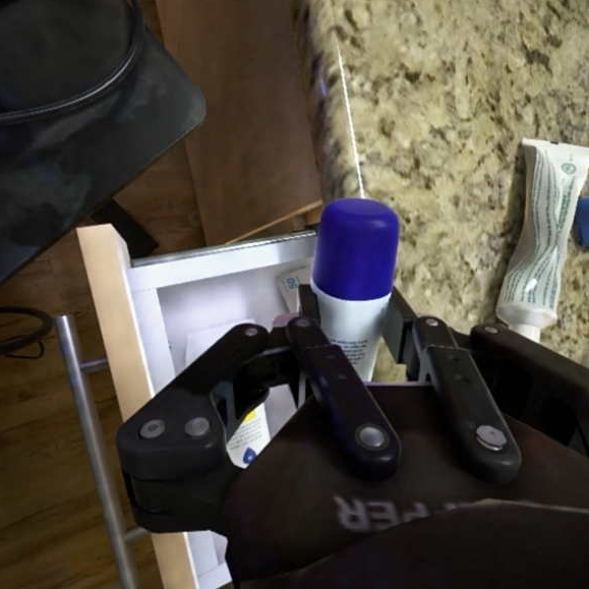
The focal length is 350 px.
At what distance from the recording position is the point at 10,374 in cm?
82.7

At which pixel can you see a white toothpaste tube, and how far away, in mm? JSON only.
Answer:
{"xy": [530, 273], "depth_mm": 238}

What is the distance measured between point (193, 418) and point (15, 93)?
11.39 inches

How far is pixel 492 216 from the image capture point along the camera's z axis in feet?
0.846

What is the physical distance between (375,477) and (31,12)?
1.165ft

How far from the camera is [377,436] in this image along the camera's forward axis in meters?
0.071

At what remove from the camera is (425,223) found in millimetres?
234

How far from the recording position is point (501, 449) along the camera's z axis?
2.79 inches

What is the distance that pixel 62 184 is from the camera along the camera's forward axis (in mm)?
251

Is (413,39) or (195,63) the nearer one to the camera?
(413,39)

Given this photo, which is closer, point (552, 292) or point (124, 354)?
point (124, 354)

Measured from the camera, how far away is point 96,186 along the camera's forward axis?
25.9cm

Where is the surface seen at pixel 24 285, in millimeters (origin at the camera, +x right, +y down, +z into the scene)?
(-653, -23, 829)

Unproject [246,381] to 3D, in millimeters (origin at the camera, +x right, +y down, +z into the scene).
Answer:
(-17, 30, 119)

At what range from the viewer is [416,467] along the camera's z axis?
7.3cm

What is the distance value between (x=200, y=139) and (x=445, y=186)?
0.589 metres

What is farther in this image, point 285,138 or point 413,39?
point 285,138

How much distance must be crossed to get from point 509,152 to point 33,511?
3.912ft
